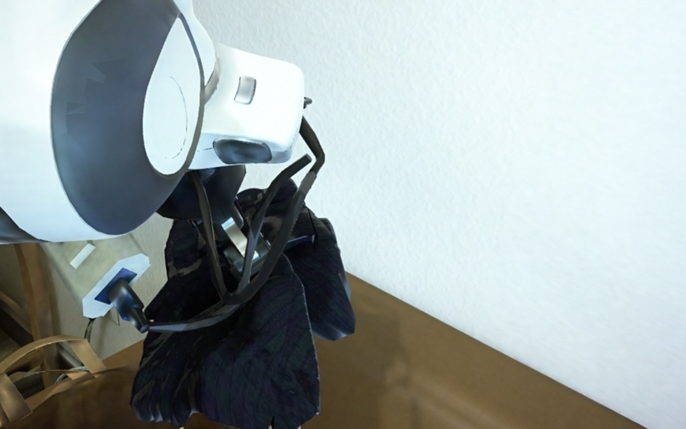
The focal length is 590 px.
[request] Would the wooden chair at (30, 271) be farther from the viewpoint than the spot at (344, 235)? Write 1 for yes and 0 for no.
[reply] 1
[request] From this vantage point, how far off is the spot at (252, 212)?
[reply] Roughly 22.8 in from the viewpoint.
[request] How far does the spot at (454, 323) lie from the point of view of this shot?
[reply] About 30.4 in from the camera.
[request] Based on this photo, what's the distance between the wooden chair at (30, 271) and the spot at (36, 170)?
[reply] Close to 58.3 in.
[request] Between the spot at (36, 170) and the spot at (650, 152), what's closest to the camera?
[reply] Going with the spot at (36, 170).
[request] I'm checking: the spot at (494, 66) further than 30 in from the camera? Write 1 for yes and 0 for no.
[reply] 0
